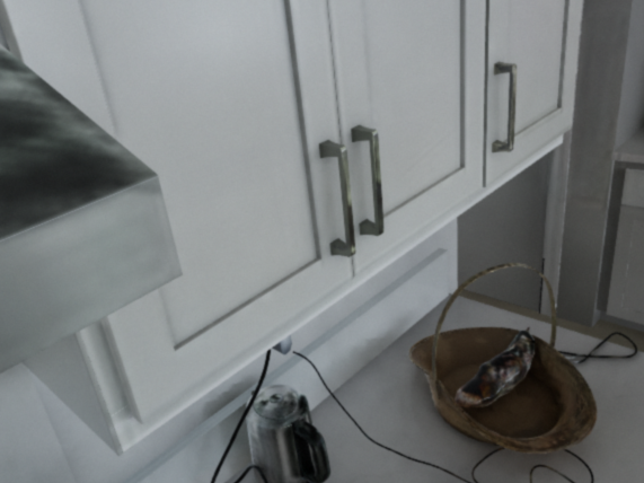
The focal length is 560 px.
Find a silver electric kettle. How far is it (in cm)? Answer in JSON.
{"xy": [288, 444], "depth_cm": 103.5}
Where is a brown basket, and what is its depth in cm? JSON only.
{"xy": [557, 404], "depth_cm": 118.2}
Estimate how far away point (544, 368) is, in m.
1.228
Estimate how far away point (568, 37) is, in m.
1.050
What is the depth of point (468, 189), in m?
0.930
